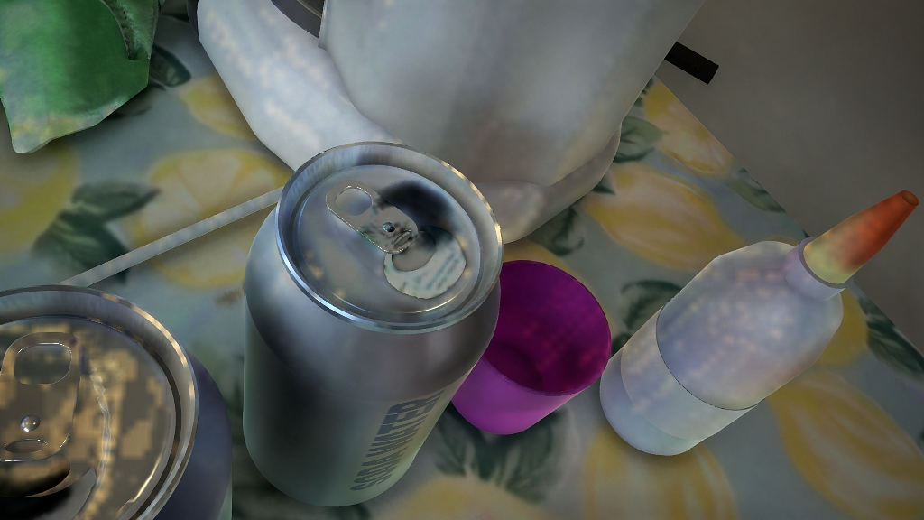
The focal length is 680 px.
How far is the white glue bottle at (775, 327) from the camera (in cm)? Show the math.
Real span: about 4.5 cm
Edges: (723, 254), (805, 370)
Span in the image = sqrt((805 - 723)^2 + (370 - 254)^2) = 142 px
Depth = focal length * real span / span in the image = 680 * 4.5 / 142 = 21.5 cm
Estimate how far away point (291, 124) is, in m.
0.292
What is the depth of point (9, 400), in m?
0.116
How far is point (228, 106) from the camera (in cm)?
32.9
